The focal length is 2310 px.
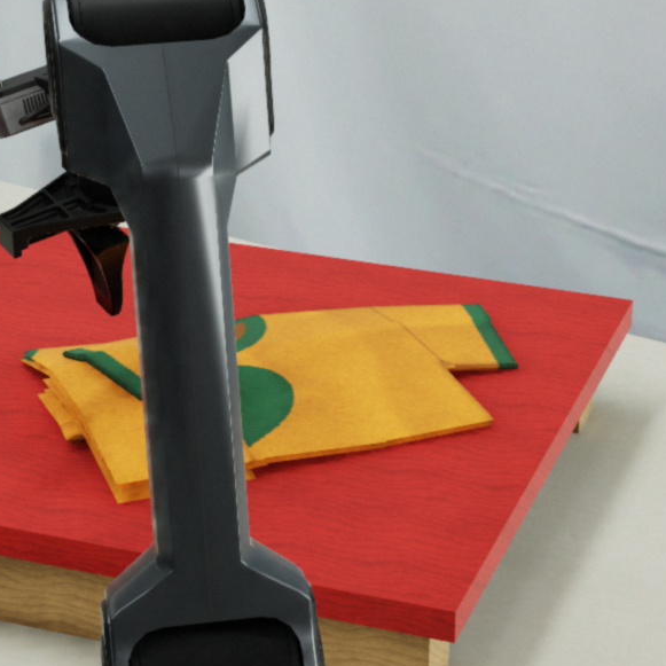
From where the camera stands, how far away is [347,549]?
1.295m

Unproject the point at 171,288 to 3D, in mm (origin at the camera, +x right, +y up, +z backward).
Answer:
(-69, 19, -982)

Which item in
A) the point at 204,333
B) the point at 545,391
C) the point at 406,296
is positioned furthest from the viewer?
the point at 406,296

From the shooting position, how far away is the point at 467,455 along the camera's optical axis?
4.585 ft

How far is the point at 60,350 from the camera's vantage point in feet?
4.927

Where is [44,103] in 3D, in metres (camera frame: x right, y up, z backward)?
(-0.170, 0.135, -1.358)

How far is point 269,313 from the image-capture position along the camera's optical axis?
1583 mm

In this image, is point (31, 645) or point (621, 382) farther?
point (621, 382)

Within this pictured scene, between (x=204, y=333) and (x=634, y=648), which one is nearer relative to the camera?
(x=204, y=333)

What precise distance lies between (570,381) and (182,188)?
0.568 meters

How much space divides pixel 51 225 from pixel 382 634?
30.1 cm

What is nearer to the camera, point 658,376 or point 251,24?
point 251,24

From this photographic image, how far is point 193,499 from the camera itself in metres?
1.002

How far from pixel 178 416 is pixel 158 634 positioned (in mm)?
103

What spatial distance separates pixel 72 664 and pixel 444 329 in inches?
14.29

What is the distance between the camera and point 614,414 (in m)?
1.623

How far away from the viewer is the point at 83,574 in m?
1.338

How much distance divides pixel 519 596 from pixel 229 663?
41.8 centimetres

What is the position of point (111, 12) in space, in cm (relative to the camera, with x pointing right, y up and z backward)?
(-9.7, 14.0, -100.7)

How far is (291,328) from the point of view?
60.65 inches

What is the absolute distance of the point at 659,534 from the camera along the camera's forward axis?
147.1cm

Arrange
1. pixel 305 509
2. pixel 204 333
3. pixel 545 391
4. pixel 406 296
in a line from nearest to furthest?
1. pixel 204 333
2. pixel 305 509
3. pixel 545 391
4. pixel 406 296
